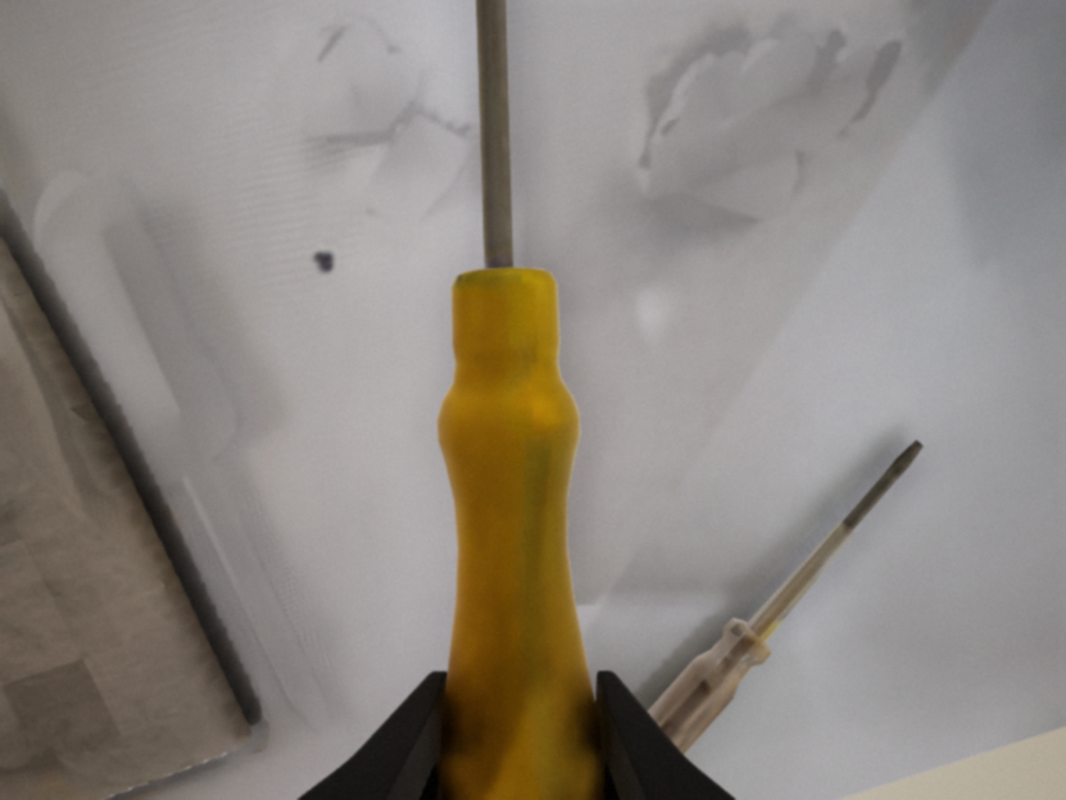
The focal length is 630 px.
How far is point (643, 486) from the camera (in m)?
0.14
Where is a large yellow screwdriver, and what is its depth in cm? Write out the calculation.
Pixel: (537, 747)
Endpoints: (442, 400), (574, 399)
Apparent span = sqrt((574 - 442)**2 + (400 - 399)**2) = 132 px
Real span ~ 2.0 cm
Distance = focal length * real span / apparent span = 630 * 2.0 / 132 = 9.5 cm
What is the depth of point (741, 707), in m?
0.15
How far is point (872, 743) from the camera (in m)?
0.15
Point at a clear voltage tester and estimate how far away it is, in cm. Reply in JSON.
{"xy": [714, 672], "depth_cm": 14.1}
